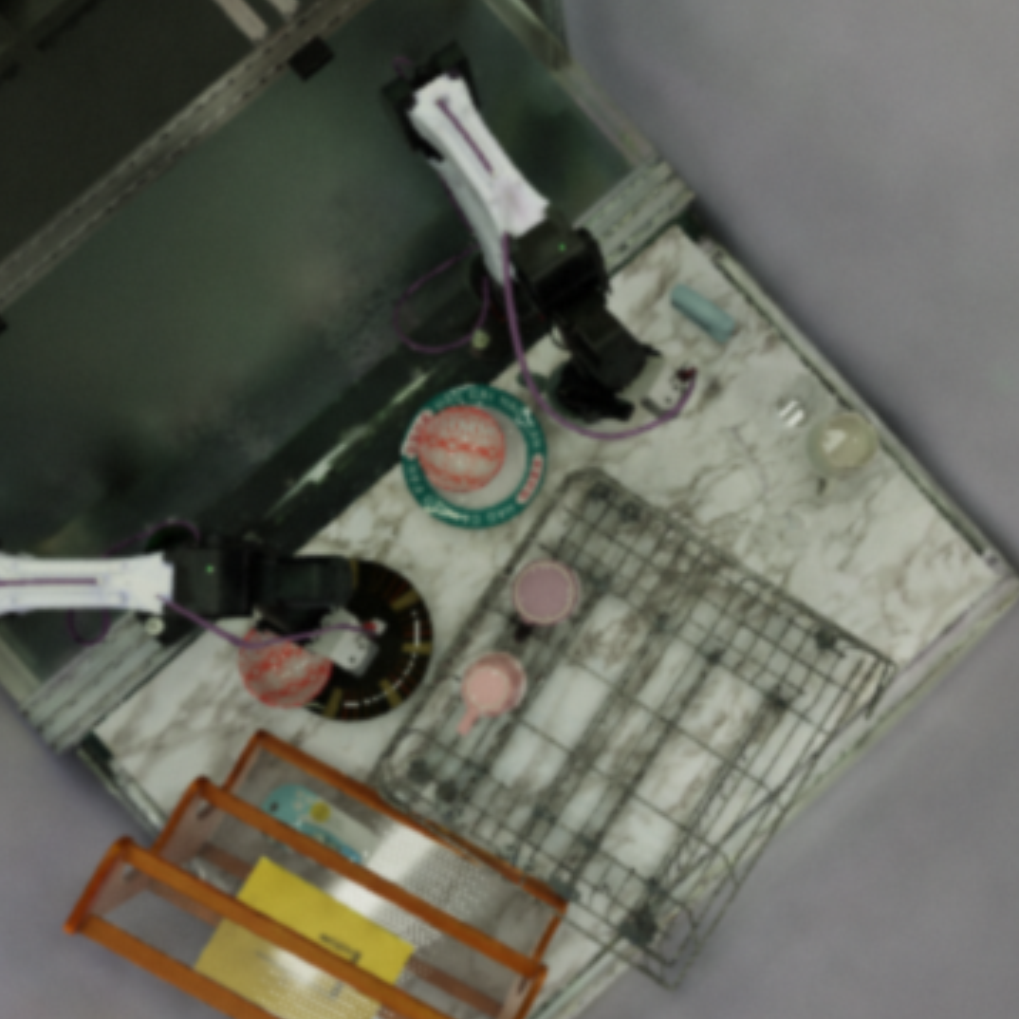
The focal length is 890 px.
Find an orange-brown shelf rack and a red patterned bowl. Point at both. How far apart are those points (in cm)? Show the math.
Orange-brown shelf rack: at (453, 989), depth ≈ 109.3 cm
Red patterned bowl: at (448, 442), depth ≈ 126.4 cm
Difference in the image plane ≈ 68.8 cm
Depth difference = 126.4 − 109.3 = 17.1 cm
Straight-line distance = √(difference in the image plane² + depth difference²) = √(68.8² + 17.1²) = 70.9 cm
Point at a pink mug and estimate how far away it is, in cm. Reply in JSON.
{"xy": [482, 681], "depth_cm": 112.3}
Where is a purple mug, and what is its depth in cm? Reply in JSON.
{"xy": [547, 582], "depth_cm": 116.3}
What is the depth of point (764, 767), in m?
1.273
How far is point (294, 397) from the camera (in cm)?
128.5
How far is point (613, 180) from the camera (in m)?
1.314
